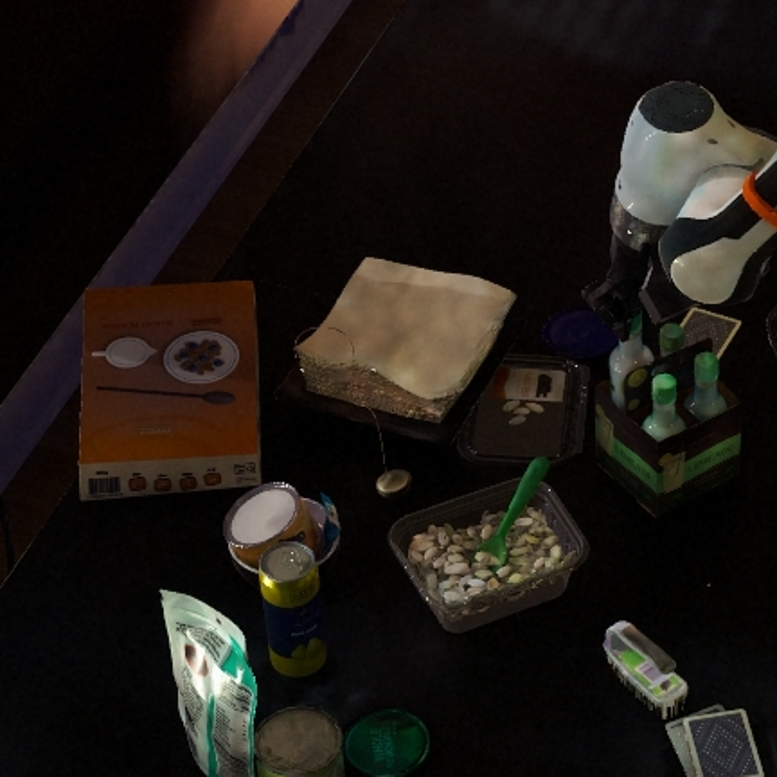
Query: Give me the width of the orange box near (182, 437), please.
Result: 0.19 metres
Query: Give me the width of the can near (294, 585), please.
Result: 0.06 metres
